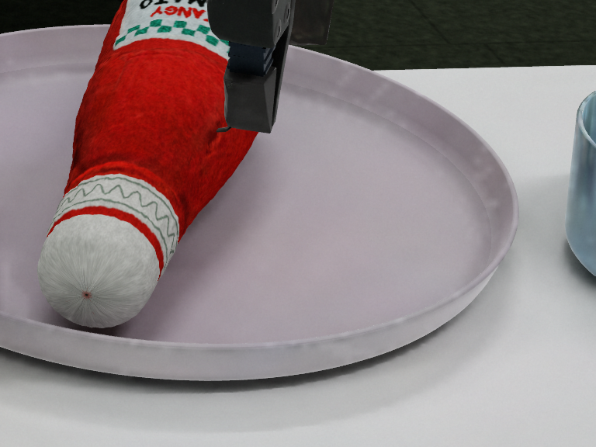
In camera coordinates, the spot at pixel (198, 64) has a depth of 744 mm.
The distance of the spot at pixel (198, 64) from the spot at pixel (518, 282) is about 149 mm.
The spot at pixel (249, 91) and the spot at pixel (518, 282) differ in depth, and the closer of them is the spot at pixel (249, 91).
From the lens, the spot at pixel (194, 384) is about 673 mm away.
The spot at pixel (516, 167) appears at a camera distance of 851 mm.
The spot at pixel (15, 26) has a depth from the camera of 2389 mm.
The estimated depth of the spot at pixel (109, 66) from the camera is 749 mm.
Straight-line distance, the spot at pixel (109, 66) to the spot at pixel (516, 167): 198 mm.
